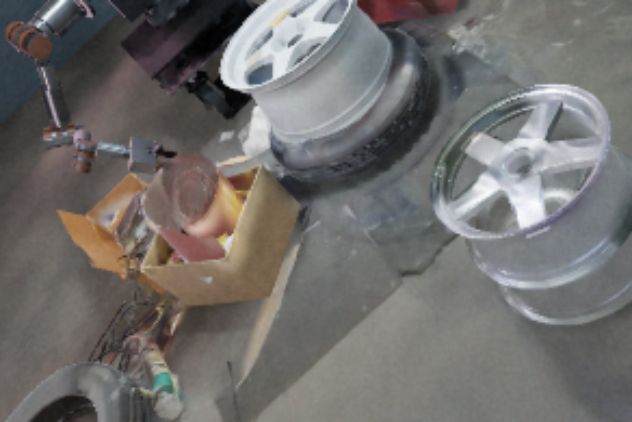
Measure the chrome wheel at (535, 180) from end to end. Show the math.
Actual span ≈ 41.5 cm
Edge pixels: (477, 110), (603, 262)
Apparent span = sqrt((603 - 477)^2 + (262 - 110)^2) = 197 px
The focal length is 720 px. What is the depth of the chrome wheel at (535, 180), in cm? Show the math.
Depth = focal length * actual span / apparent span = 720 * 41.5 / 197 = 151.7 cm
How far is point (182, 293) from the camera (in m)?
2.17
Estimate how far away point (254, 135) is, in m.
2.53
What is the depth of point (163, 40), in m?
2.70
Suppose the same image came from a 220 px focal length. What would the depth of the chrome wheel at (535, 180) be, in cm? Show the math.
Depth = focal length * actual span / apparent span = 220 * 41.5 / 197 = 46.3 cm
